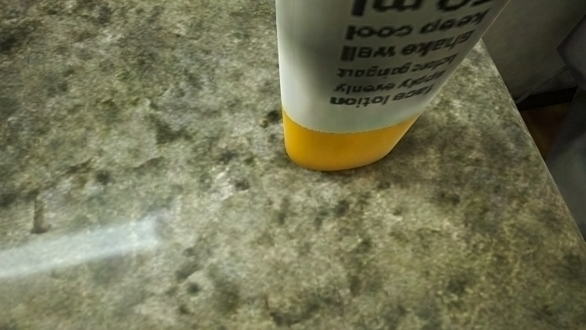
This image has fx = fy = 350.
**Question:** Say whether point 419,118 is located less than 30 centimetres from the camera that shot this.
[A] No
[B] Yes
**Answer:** [B] Yes

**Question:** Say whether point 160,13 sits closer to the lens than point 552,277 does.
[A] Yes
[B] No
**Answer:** [B] No

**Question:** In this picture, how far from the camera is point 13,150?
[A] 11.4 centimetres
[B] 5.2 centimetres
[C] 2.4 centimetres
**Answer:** [A] 11.4 centimetres

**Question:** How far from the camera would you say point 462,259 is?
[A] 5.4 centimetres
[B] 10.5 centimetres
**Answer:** [B] 10.5 centimetres

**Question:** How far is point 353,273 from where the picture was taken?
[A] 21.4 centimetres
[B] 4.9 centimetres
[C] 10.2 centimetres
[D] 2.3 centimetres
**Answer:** [C] 10.2 centimetres

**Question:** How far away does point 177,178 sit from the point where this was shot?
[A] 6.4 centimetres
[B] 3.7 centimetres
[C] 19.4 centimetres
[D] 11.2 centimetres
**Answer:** [D] 11.2 centimetres

